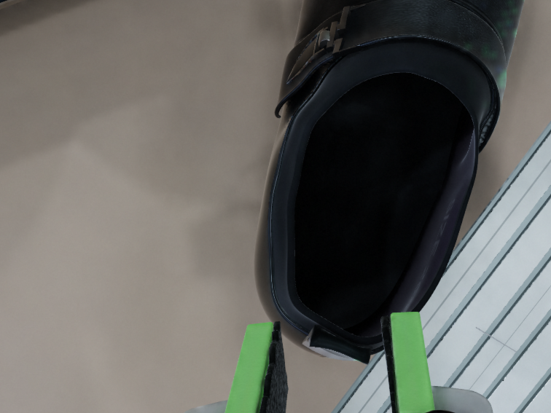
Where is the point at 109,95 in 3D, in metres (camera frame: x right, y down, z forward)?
(-0.079, -0.054, 0.310)

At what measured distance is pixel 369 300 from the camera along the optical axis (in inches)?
10.85

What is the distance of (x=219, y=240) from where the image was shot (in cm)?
31.8

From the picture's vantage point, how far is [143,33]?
30.4cm

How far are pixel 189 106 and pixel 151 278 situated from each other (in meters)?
0.09

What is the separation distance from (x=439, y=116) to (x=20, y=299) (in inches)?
8.99

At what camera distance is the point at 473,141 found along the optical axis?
21.6 cm

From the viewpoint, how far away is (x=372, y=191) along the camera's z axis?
27.8cm

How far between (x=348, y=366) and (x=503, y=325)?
18.7 centimetres

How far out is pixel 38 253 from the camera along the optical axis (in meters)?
0.32

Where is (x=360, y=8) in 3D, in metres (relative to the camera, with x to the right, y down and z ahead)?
(0.032, -0.073, 0.227)

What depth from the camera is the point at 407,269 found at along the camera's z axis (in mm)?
269

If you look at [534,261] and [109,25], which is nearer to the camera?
[109,25]

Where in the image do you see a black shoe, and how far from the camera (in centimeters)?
(426, 99), 27.3 centimeters

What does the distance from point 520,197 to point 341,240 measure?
21.8 centimetres

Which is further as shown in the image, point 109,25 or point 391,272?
point 109,25

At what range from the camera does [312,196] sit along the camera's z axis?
277 millimetres

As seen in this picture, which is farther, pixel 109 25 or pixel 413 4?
pixel 109 25
